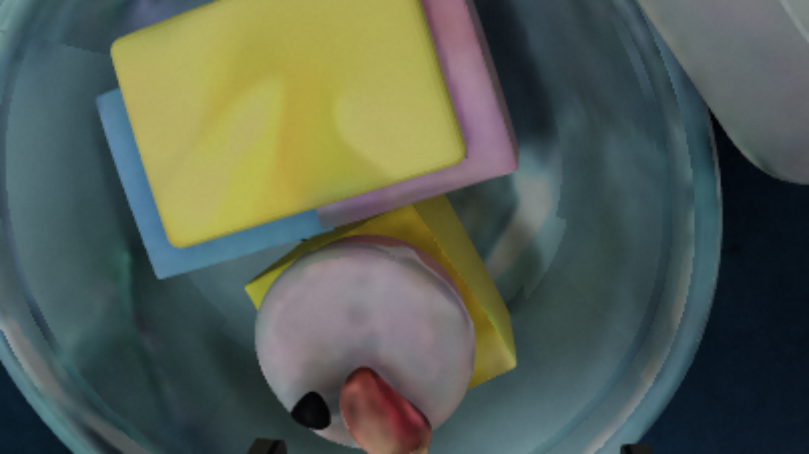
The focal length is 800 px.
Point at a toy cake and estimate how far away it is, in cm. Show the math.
Position in the image: (366, 336)
Opposite edges: (269, 285), (465, 395)
Apparent span = √((465 - 269)² + (395 - 285)²) = 225 px
Actual span ≈ 6.8 cm
Distance from the camera = focal length · actual span / apparent span = 800 · 6.8 / 225 = 24.2 cm
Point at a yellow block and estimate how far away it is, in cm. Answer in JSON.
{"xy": [286, 81], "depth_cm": 24.4}
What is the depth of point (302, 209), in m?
0.249
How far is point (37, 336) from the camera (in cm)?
24.9
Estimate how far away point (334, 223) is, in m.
0.259
